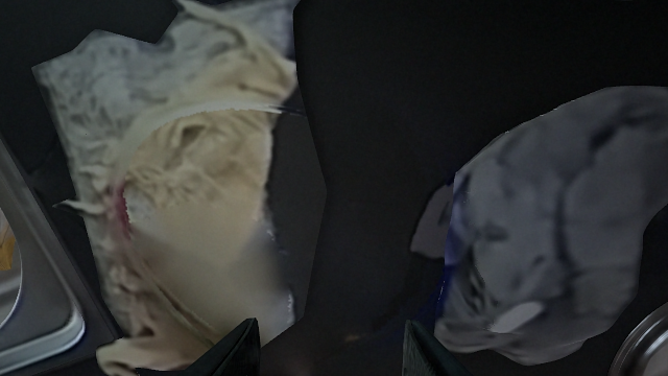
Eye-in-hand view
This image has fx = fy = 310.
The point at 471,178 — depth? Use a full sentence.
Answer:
The distance from the camera to the point at 471,178 comes out to 17.5 centimetres.
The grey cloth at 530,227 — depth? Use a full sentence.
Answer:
The distance from the camera to the grey cloth at 530,227 comes out to 15.7 centimetres.
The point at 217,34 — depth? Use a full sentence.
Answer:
The distance from the camera to the point at 217,34 comes out to 17.6 centimetres.
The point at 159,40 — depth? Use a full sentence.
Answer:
The distance from the camera to the point at 159,40 comes out to 17.7 centimetres.
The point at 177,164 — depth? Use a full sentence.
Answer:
The distance from the camera to the point at 177,164 comes out to 18.5 centimetres.
